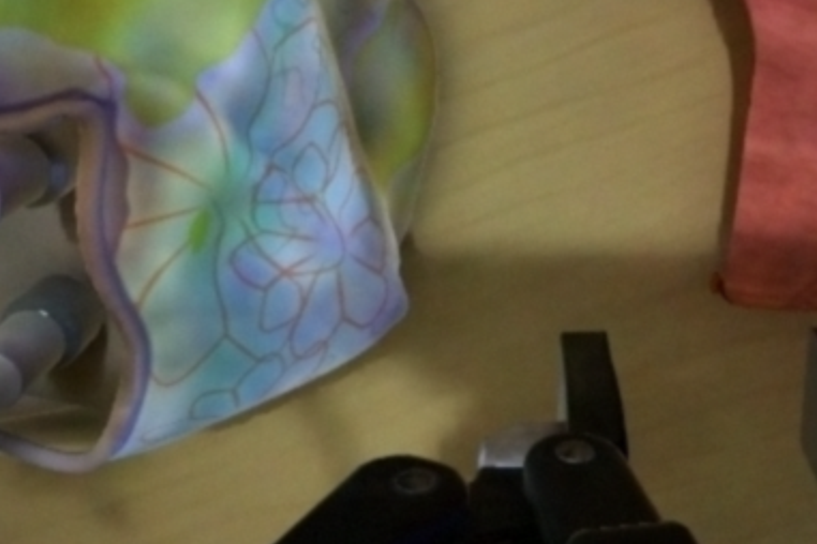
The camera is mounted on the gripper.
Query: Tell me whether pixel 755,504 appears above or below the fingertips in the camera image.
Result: below
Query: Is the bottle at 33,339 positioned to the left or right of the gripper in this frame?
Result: left
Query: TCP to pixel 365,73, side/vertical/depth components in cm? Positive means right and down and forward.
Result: [-6.7, -3.2, +10.6]
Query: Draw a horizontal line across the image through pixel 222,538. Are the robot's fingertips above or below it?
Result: above
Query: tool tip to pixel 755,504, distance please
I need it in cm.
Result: 18.7
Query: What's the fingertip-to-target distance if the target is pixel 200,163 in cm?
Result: 10.4
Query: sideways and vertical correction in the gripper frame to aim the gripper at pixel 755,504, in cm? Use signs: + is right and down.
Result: [+4.6, +11.1]
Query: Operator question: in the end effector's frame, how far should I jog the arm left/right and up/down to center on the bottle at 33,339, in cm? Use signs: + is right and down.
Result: [-13.9, +2.2]
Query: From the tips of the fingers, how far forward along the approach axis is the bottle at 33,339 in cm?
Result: 6.7
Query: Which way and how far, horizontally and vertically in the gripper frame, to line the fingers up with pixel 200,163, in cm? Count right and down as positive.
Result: [-9.0, -2.5]
